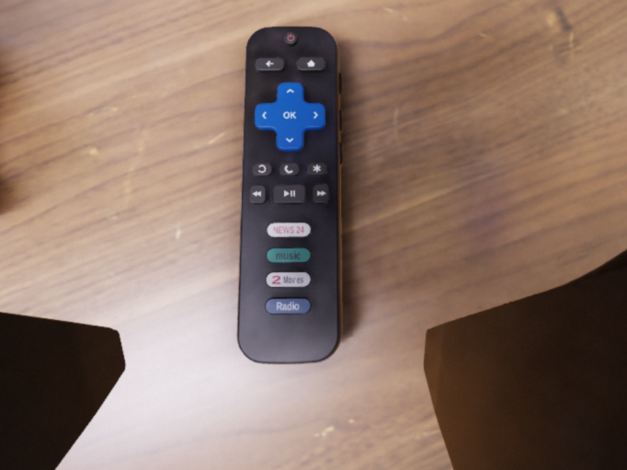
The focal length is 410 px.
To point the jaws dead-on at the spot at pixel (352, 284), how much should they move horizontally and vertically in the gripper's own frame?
22 millimetres right and 29 millimetres down

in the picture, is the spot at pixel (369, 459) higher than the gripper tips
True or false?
false

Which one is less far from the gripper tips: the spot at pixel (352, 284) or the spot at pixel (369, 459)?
the spot at pixel (352, 284)

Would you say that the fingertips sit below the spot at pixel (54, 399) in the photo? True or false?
false

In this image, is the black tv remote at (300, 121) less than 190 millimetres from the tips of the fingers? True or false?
true

